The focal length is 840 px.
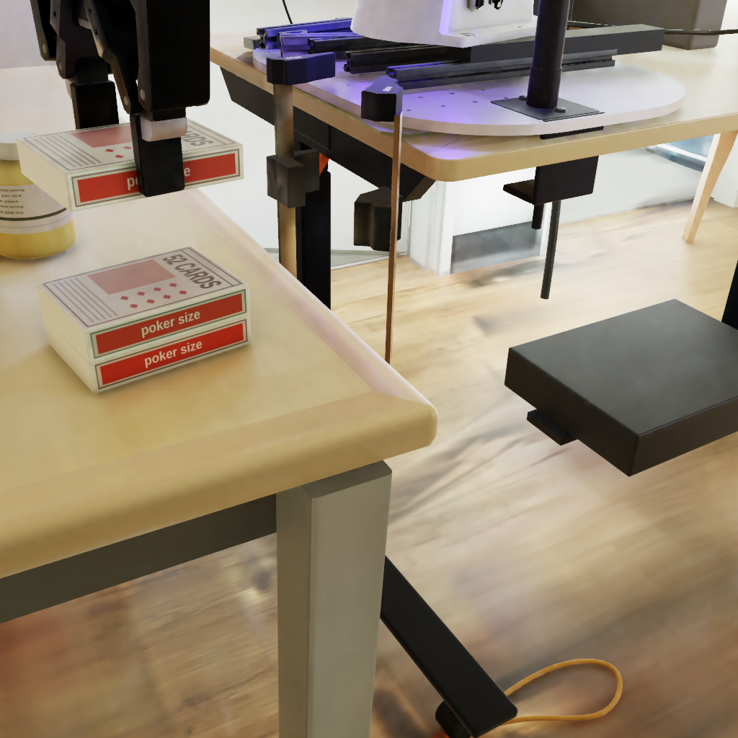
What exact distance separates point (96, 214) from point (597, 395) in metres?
1.11

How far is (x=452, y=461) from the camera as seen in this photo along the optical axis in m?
1.66

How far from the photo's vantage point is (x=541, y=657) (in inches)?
49.22

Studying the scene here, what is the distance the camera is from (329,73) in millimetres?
850

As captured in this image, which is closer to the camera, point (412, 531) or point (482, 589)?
point (482, 589)

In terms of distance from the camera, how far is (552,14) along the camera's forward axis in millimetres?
754

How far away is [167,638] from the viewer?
126.6 cm

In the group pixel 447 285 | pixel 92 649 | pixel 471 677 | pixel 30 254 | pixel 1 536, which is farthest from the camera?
pixel 447 285

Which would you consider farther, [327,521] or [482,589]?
[482,589]

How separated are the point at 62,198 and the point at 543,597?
114.8 cm

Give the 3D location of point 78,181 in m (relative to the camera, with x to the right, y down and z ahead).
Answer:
(-0.129, -0.083, 0.374)

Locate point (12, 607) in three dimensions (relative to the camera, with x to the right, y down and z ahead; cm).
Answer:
(-17.1, 11.5, 40.5)

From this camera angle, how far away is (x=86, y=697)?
117.4 cm

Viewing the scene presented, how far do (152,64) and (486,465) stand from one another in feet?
4.54

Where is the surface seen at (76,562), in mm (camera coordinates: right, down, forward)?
(-143, 94, 411)

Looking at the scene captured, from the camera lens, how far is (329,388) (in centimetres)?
42.7

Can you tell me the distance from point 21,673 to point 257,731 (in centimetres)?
35.9

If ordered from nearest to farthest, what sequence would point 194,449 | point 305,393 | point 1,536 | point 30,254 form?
point 1,536
point 194,449
point 305,393
point 30,254

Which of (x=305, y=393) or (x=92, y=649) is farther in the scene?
(x=92, y=649)

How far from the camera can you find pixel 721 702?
119.0 cm

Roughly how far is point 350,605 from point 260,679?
83.5 centimetres

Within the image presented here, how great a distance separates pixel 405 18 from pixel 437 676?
0.77m

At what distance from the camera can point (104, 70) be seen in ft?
1.40
